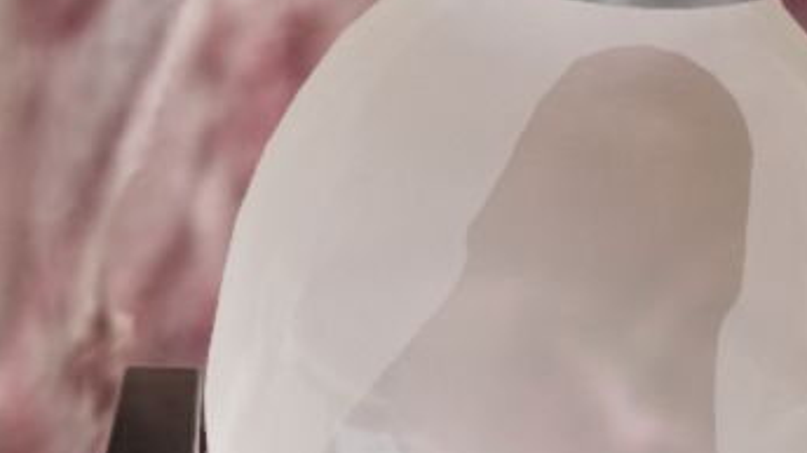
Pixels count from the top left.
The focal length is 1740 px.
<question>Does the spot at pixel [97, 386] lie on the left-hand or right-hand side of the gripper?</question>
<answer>left</answer>
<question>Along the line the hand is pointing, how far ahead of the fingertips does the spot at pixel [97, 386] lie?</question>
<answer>about 6mm</answer>
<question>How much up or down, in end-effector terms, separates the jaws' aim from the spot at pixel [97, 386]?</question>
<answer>up: 4mm</answer>
